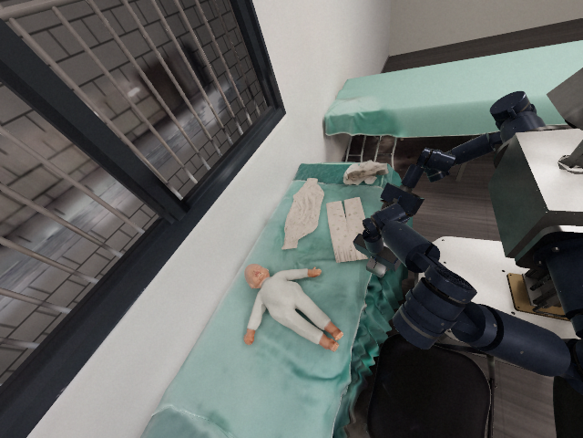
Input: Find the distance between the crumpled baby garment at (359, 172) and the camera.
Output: 124 centimetres
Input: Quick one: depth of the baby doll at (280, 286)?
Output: 88 centimetres
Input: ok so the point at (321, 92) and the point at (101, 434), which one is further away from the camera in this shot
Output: the point at (321, 92)
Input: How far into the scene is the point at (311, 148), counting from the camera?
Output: 172 centimetres
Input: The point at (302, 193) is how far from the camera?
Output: 133 centimetres
